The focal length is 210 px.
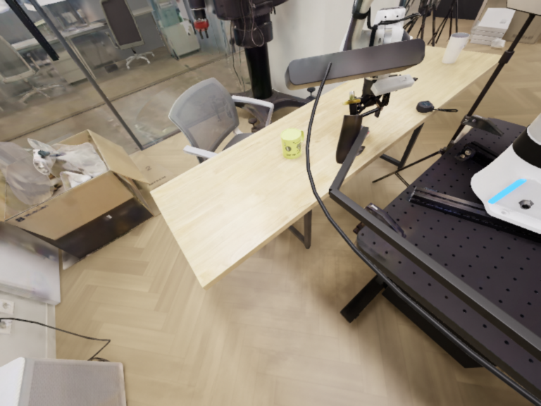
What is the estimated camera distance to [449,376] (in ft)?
2.98

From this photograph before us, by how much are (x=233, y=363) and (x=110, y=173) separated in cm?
129.9

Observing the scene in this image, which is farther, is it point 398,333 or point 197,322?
point 197,322

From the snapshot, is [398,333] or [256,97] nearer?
[398,333]

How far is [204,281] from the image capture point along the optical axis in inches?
24.22

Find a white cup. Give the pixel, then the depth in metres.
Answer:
(456, 42), 1.148 metres

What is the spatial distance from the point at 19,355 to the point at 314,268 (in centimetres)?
154.0

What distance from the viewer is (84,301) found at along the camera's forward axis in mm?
1346

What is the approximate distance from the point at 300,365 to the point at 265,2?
2.33 meters

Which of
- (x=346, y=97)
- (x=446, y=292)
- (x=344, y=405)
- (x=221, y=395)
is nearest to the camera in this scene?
(x=446, y=292)

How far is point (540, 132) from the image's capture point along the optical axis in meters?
0.36

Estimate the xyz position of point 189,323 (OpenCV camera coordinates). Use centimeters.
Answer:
(-44.9, 67.2, 118.0)

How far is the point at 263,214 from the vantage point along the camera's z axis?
2.415 ft

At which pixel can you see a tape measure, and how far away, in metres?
[430,106], 0.940 metres

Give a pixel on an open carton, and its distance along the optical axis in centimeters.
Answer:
(83,182), 130.7 centimeters

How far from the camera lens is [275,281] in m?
1.26

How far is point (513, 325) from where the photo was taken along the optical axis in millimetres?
150

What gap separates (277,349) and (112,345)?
3.000 ft

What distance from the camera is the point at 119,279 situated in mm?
1408

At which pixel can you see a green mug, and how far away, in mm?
[291,142], 830 mm

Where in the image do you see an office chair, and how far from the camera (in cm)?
(215, 116), 127.0 cm

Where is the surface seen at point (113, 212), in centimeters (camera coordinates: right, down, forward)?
(-110.1, 6.7, 148.9)
